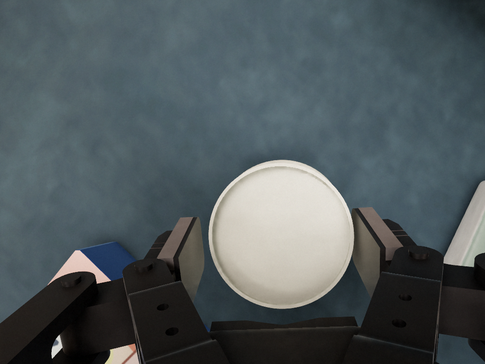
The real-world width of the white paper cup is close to 5.3 cm.
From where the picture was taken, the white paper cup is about 14.9 cm away.
